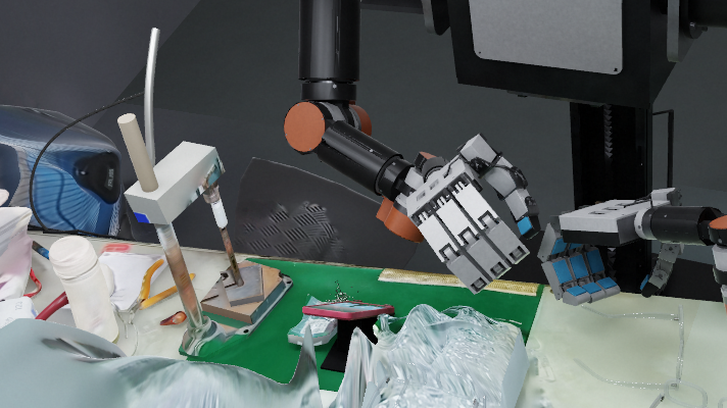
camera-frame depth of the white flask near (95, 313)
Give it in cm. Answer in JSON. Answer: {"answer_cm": 159}
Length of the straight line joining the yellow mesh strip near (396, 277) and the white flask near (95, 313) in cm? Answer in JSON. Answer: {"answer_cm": 48}
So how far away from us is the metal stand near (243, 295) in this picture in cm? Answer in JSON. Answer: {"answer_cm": 164}
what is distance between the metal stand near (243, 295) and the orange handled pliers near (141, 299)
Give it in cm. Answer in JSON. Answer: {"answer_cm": 19}
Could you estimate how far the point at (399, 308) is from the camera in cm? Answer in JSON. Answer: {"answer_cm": 161}
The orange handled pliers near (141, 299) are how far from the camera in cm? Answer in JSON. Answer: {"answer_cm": 172}
